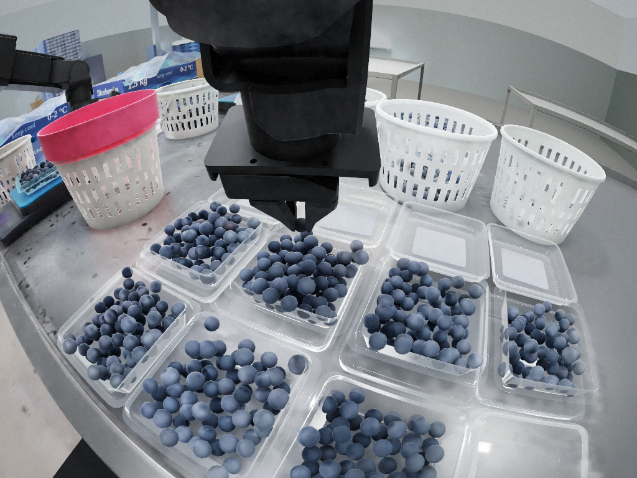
The depth of the open clamshell at (530, 278) is 29.0 centimetres.
The depth of the blueberries at (244, 419) is 16.6 centimetres.
The depth of the white basket at (557, 208) is 30.1 centimetres.
The depth of pixel (371, 315) is 22.2 centimetres.
The depth of pixel (114, 97) is 37.8 centimetres.
The depth of pixel (87, 244) is 33.2 centimetres.
Of pixel (79, 235) and pixel (56, 373), the shallower in depth is pixel (56, 373).
